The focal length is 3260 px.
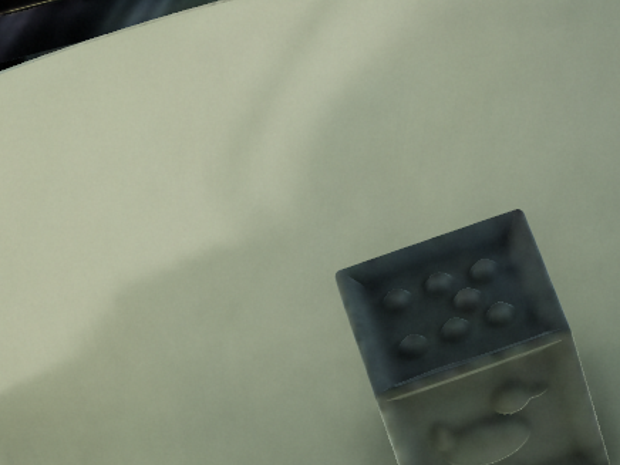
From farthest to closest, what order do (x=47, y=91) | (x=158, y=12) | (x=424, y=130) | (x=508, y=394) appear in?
1. (x=158, y=12)
2. (x=47, y=91)
3. (x=424, y=130)
4. (x=508, y=394)

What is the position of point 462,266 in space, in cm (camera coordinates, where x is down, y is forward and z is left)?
(0.9, 88.8, -4.2)

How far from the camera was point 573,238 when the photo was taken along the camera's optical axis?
3.154 ft

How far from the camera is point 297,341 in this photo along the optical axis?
3.147 feet

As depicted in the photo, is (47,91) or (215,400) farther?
(47,91)

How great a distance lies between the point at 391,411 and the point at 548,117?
179 mm

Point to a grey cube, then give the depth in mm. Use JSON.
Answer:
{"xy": [491, 397], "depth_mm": 864}

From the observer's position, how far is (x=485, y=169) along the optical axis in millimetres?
995

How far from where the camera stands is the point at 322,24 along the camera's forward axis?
107.3 cm

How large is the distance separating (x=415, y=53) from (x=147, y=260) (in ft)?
0.378

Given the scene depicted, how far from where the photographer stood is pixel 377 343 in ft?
2.858

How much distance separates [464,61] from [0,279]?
16.2cm

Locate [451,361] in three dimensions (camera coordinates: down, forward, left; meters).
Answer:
(0.034, 0.859, -0.037)

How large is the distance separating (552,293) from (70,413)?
17.1 cm

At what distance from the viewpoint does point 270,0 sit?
1090mm

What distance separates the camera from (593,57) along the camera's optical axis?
1022 mm

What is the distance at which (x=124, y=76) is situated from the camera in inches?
42.54
